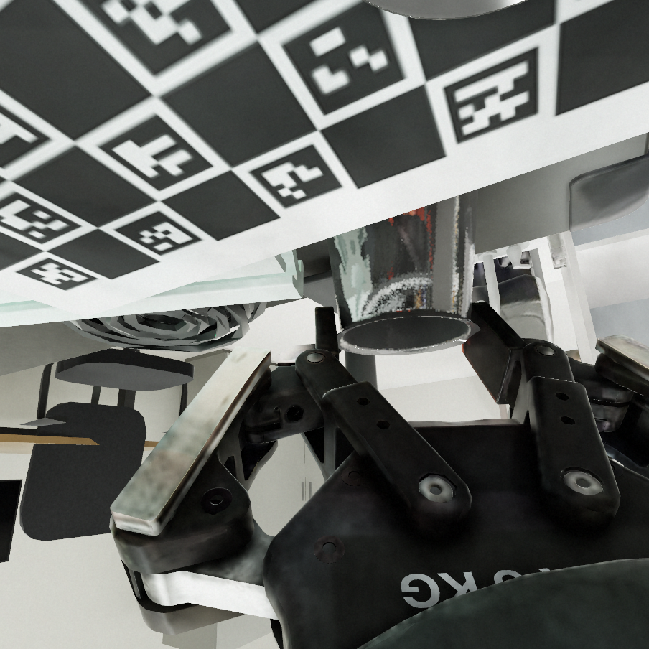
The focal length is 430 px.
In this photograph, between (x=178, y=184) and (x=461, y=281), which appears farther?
(x=461, y=281)

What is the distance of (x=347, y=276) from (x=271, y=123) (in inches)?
3.11

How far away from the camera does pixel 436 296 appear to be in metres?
0.141

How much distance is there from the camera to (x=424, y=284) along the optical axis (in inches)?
5.53

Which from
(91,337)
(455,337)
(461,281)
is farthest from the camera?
(91,337)

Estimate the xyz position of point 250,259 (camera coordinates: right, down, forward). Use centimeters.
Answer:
(-2.1, -1.9, 12.4)

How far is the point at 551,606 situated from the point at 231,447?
0.240 ft

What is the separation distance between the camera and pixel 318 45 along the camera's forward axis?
2.59 inches

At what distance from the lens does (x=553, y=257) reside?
62.0 centimetres

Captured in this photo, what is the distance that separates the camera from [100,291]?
0.136 m

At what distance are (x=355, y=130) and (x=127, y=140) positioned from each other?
4.2cm

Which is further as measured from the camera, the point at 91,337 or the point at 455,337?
the point at 91,337

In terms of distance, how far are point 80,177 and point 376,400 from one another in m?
0.078

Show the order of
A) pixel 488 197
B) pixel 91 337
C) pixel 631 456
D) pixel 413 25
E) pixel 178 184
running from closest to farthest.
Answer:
1. pixel 413 25
2. pixel 178 184
3. pixel 631 456
4. pixel 488 197
5. pixel 91 337

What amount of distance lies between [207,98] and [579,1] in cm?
5.7

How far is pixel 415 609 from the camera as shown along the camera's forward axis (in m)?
0.061

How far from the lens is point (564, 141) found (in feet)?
0.292

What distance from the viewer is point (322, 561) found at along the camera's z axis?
0.068 meters

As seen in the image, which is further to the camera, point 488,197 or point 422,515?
point 488,197

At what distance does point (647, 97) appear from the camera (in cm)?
8.0

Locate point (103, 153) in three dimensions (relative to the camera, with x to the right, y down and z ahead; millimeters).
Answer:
(-42, -32, 82)

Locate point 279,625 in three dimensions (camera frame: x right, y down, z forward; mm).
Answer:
(-8, 53, 74)

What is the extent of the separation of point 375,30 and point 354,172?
3.1cm
